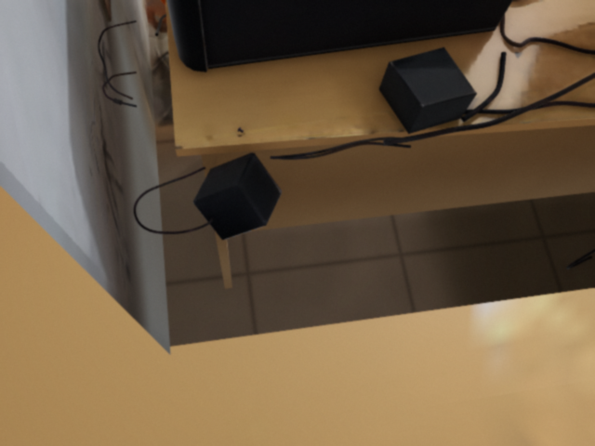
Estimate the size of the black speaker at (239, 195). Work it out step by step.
Real size ≈ 9.5 cm
Opposite edges: (206, 220), (269, 174)
Size in pixels = √((269 − 206)² + (220 − 174)²) = 78 px
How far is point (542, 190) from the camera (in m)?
1.050
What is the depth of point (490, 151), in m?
0.850
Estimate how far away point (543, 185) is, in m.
1.027
